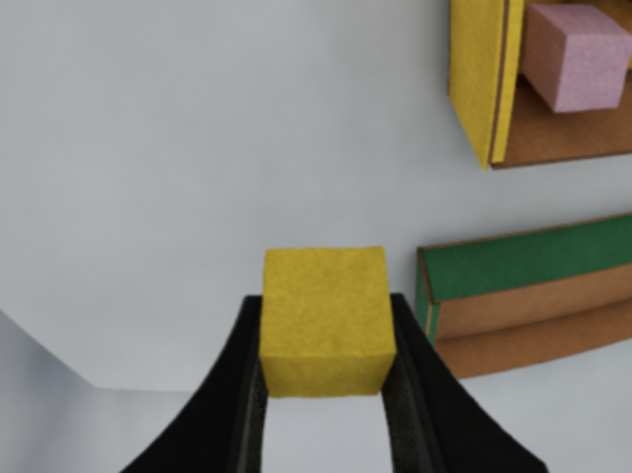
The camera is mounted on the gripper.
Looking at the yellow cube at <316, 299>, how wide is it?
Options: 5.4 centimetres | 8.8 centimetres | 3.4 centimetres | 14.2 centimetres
3.4 centimetres
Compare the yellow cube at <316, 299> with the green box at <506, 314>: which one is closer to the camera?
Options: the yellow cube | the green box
the yellow cube
